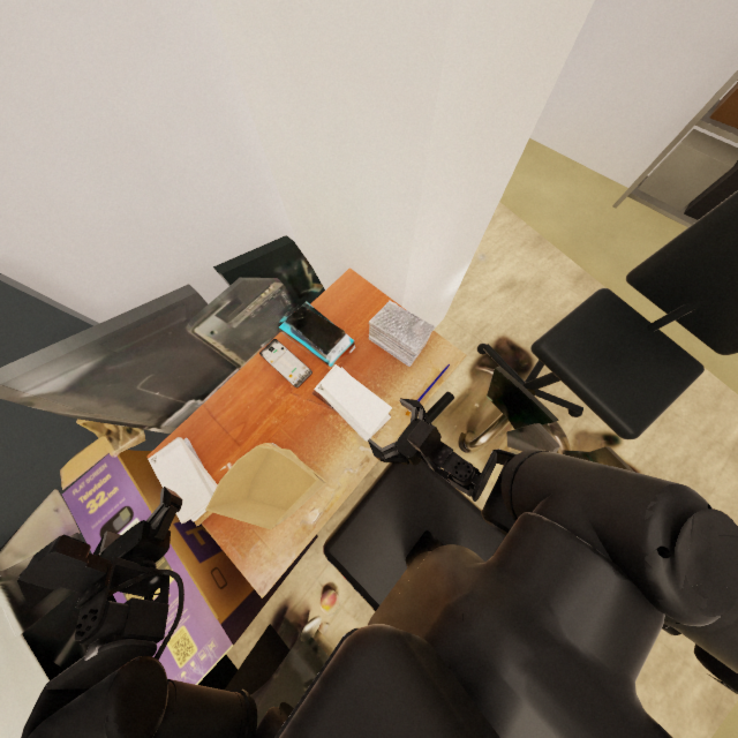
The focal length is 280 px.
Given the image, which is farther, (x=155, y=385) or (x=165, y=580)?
(x=155, y=385)

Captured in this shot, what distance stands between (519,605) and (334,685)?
0.14 meters

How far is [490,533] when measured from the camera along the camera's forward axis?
115.4 cm

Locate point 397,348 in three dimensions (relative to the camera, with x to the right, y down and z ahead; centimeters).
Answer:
(7.6, -5.4, 76.0)

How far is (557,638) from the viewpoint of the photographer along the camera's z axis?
177 mm

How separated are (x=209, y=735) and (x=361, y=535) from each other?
2.790ft

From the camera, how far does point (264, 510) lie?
25.21 inches

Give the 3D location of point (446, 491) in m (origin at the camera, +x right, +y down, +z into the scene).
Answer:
(0.334, 0.526, 1.207)

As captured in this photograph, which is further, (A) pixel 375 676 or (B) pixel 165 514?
(B) pixel 165 514

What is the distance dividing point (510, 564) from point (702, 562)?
0.12 metres

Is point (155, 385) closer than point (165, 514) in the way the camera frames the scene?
No

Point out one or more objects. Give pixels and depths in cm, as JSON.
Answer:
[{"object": "open cardboard box", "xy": [276, 472], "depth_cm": 71.2}, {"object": "opened phone chassis", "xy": [279, 362], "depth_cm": 80.4}, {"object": "white box", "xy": [336, 388], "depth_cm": 71.0}]

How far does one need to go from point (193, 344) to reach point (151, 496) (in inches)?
15.10

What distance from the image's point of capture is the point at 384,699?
112mm

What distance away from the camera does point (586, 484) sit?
226 millimetres

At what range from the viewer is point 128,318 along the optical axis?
1.687ft

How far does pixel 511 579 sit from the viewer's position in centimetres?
20.9

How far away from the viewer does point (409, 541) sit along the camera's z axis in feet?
3.78
